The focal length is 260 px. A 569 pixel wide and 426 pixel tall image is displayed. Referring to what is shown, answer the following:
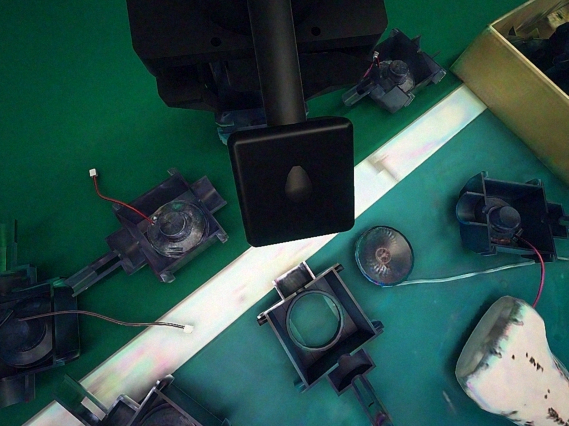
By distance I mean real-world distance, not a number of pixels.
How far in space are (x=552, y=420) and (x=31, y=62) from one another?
52.6 centimetres

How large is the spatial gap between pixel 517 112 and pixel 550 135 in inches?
1.40

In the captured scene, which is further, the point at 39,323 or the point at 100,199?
the point at 100,199

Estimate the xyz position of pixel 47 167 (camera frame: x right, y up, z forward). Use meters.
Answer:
(-0.209, 0.040, 0.227)

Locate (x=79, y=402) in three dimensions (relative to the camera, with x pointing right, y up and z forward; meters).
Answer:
(-0.125, -0.116, 0.158)

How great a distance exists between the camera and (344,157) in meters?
0.09

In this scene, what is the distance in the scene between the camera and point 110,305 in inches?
7.83

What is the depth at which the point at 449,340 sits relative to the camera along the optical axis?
0.21 meters

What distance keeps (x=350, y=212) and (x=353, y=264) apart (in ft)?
0.46

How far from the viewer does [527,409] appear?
0.17 metres

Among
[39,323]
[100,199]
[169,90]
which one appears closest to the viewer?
[169,90]

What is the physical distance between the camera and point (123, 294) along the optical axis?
0.662 ft

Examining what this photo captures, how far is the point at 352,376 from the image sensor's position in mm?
175

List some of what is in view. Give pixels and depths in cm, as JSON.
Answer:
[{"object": "dark housing", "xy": [166, 405], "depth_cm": 17.5}, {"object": "black speaker housing", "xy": [160, 229], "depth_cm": 19.5}, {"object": "dark round disc", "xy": [387, 254], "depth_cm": 20.8}, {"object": "open black housing", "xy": [484, 216], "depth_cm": 21.1}]

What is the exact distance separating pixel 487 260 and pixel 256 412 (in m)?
0.23

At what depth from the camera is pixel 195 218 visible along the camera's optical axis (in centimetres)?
21.0

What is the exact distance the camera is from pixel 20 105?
0.796ft

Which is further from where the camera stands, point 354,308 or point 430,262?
point 430,262
